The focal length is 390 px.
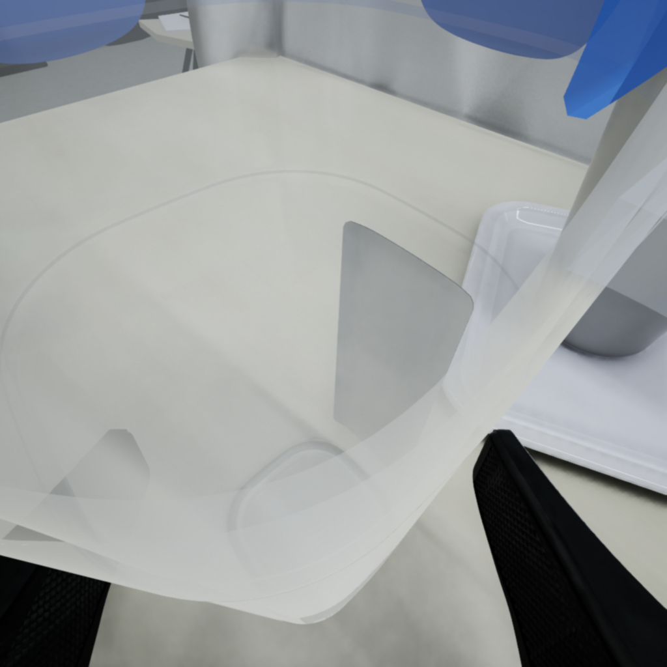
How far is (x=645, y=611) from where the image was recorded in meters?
0.065

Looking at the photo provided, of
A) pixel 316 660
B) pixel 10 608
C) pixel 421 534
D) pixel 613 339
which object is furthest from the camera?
pixel 613 339

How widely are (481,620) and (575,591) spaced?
88 millimetres

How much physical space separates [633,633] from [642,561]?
11.8cm

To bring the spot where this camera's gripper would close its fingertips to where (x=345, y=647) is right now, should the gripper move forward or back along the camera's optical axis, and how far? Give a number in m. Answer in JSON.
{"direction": "forward", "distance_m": 0.024}

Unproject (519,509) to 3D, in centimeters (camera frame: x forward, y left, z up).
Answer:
(8.8, -4.2, -3.9)

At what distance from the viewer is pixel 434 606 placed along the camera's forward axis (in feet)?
0.460

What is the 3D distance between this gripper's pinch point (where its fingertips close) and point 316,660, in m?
0.079

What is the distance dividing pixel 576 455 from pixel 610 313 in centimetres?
6.9

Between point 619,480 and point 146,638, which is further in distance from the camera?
point 619,480

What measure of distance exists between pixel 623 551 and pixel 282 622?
0.431 ft

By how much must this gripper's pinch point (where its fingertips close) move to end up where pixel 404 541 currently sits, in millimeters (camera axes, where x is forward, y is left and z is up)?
(44, -35, -49)

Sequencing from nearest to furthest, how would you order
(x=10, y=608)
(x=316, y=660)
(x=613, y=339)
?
(x=10, y=608), (x=316, y=660), (x=613, y=339)

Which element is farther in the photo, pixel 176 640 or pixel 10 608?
pixel 176 640

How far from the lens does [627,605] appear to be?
66 millimetres

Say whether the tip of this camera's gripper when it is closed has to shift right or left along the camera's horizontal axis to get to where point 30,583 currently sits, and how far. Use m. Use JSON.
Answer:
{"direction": "left", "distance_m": 0.049}

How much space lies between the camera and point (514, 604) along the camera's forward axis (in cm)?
9.2

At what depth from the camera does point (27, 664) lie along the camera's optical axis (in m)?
0.072

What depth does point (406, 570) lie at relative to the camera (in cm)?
14.7

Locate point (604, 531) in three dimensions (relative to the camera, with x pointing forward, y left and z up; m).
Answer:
(0.156, -0.108, -0.079)

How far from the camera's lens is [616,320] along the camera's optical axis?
18.3 centimetres

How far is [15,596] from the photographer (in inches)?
2.73

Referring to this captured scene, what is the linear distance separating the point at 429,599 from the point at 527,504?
0.083m

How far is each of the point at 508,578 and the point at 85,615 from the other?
0.099 m

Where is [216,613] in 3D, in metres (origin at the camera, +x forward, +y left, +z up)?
(0.139, 0.042, -0.099)

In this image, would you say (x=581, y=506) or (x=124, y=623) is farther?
(x=581, y=506)

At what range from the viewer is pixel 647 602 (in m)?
0.067
